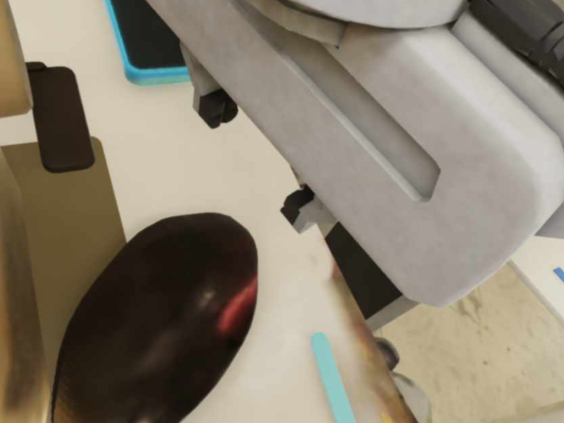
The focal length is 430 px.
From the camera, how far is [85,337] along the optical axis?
0.586 ft

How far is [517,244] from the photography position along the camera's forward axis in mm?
104

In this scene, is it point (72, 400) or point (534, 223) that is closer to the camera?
point (534, 223)

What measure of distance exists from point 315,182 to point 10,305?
0.119m

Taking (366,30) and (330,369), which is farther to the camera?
(330,369)

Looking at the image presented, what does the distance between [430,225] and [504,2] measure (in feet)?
0.191

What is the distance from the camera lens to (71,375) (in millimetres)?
174

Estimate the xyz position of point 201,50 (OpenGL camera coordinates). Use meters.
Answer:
(-0.031, 0.062, -0.168)

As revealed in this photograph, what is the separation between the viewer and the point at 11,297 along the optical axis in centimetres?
16.7

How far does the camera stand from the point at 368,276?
591 mm

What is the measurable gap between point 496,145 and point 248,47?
87 millimetres

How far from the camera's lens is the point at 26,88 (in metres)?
0.131

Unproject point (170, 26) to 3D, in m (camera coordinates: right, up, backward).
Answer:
(-0.045, 0.076, -0.179)

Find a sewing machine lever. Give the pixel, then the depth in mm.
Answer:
(62,126), 196 mm

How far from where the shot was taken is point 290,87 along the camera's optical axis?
0.455 feet

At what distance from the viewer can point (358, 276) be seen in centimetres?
61.4

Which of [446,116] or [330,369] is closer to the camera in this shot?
[446,116]

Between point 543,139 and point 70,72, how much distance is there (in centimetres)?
20.3
